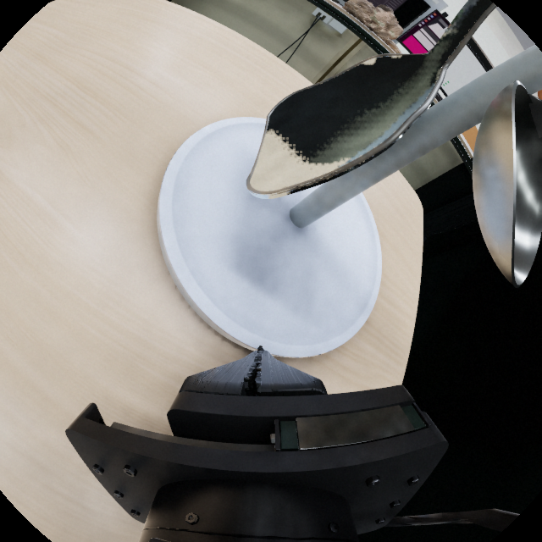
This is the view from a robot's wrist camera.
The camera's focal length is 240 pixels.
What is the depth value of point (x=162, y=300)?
12.9 cm or so.
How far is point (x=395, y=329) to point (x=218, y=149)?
Around 24.4 cm, point to point.
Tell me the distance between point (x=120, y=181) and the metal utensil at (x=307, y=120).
My estimate is 12.3 cm.
